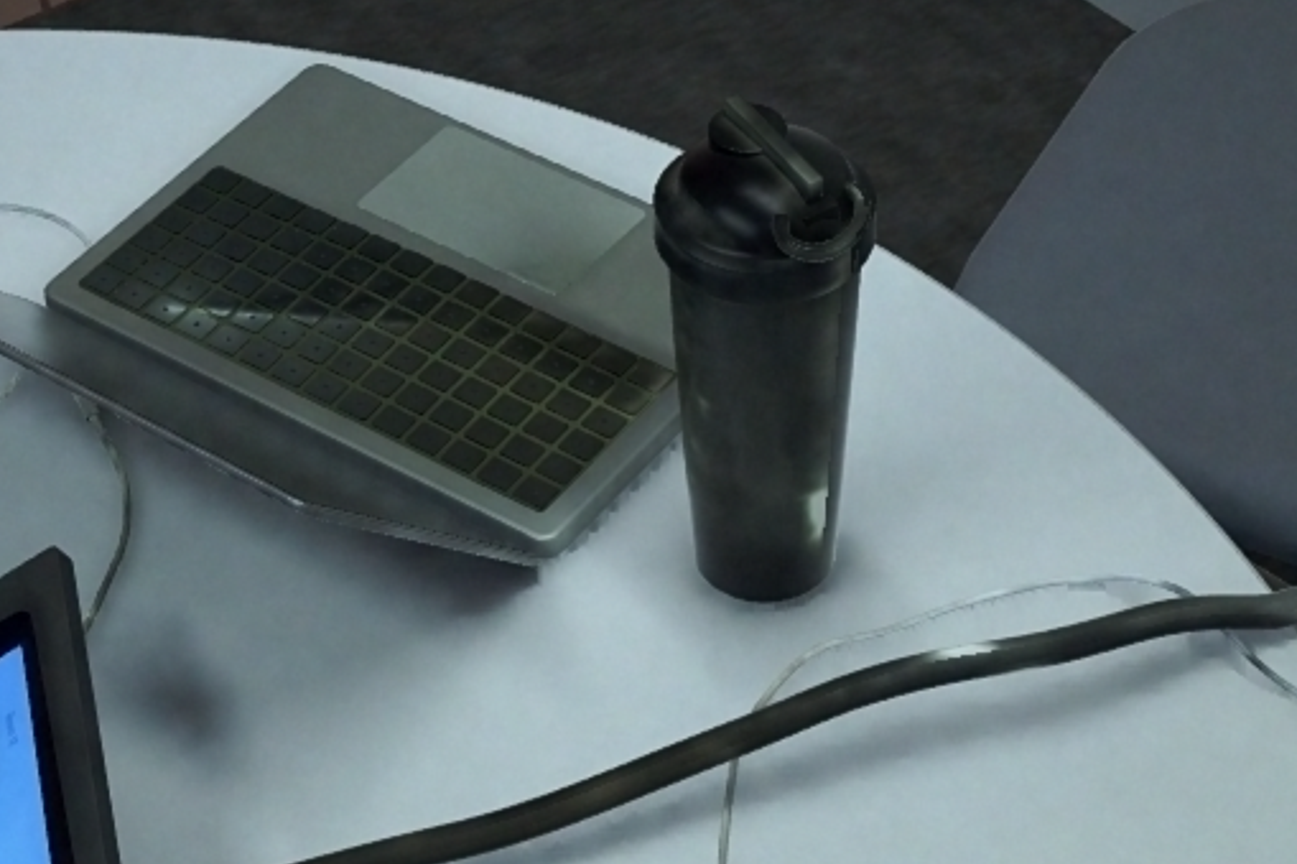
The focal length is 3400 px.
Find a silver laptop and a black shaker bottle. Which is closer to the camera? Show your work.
Silver laptop: at (447, 409), depth: about 159.1 cm
Black shaker bottle: at (768, 228), depth: about 136.1 cm
Comparison: 136.1 < 159.1
Closer to the camera: black shaker bottle
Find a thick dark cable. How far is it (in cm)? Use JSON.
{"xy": [383, 852], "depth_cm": 137.8}
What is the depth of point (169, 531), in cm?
156.3
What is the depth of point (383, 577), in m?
1.537
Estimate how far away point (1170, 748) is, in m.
1.449
